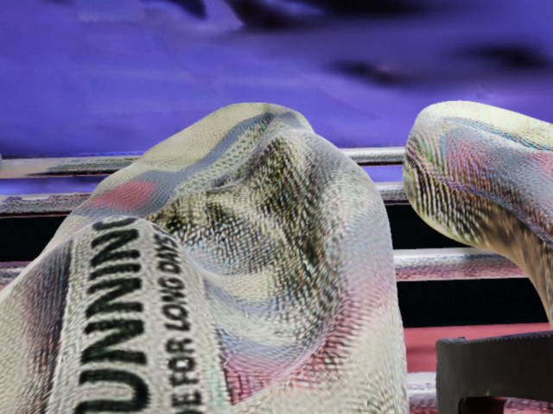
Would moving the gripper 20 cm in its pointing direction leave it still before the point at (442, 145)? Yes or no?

No.

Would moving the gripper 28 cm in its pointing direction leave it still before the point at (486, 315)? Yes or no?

Yes.

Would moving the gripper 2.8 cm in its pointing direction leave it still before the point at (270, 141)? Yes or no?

Yes.

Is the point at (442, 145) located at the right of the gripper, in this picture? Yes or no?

Yes.

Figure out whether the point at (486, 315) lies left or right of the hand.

Right.

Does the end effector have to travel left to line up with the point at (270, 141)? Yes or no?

No.

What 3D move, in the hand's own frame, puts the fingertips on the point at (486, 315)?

Right: 20.5 cm, down: 10.1 cm, forward: 38.5 cm.

